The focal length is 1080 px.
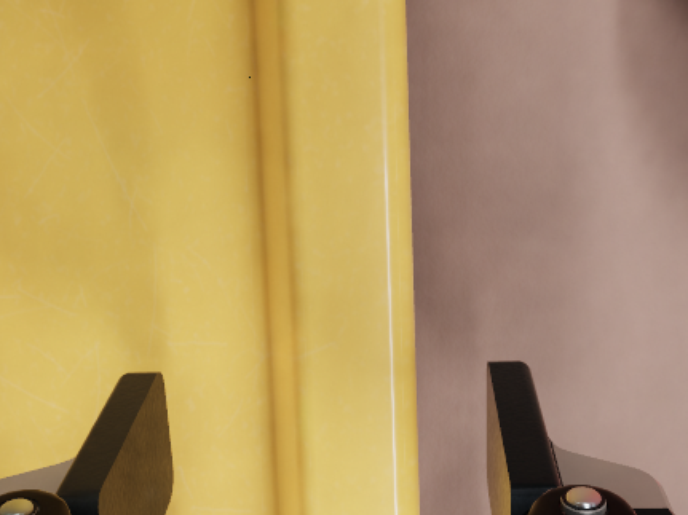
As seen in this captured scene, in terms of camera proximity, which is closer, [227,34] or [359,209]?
[359,209]

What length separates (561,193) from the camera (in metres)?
0.187

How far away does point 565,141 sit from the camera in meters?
0.185

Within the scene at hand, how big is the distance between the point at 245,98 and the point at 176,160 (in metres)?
0.016

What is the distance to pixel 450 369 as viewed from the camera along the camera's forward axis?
0.635ft

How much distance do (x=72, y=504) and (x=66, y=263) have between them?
0.069 meters

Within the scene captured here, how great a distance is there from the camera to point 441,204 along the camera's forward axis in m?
0.188

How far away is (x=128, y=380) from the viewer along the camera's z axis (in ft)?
0.529

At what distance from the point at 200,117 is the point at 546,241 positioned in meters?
0.064

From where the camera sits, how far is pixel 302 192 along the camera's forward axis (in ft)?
0.517

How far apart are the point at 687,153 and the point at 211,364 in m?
0.091

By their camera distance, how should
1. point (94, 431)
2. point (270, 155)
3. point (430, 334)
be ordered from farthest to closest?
point (430, 334) > point (270, 155) > point (94, 431)

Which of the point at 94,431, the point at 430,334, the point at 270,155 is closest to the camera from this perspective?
the point at 94,431

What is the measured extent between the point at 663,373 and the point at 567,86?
5.4 centimetres

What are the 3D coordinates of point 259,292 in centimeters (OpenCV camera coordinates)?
(-1.5, 0.6, 18.9)

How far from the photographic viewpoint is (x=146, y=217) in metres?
0.189

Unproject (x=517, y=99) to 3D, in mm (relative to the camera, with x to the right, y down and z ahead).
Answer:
(30, -27, 184)

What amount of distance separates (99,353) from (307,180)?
0.199 feet

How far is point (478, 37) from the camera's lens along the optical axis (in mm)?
183

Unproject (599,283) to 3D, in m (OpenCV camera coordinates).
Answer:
(0.045, 0.004, 0.189)

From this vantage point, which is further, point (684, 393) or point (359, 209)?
point (684, 393)

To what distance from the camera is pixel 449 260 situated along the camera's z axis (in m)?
0.190

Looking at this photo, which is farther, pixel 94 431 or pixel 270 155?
pixel 270 155
